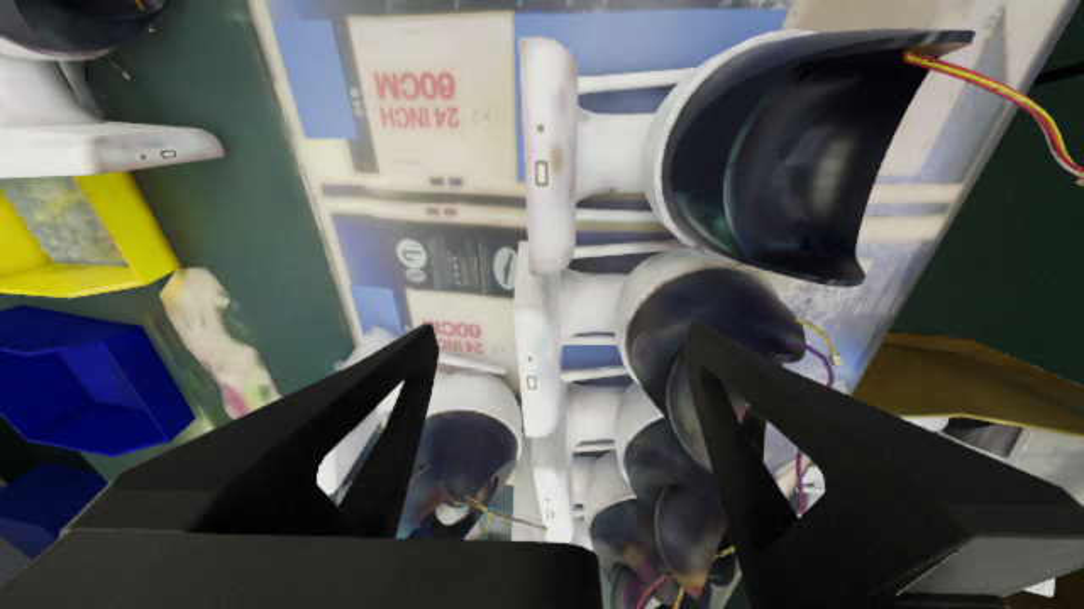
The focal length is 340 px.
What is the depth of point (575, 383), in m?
0.382
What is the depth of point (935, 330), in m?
1.023
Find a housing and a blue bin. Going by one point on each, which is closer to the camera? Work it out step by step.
Housing: pixel (778, 170), depth ≈ 17.4 cm
Blue bin: pixel (58, 356), depth ≈ 51.1 cm
Depths: 17.4 < 51.1
Closer: housing
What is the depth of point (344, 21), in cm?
25.5
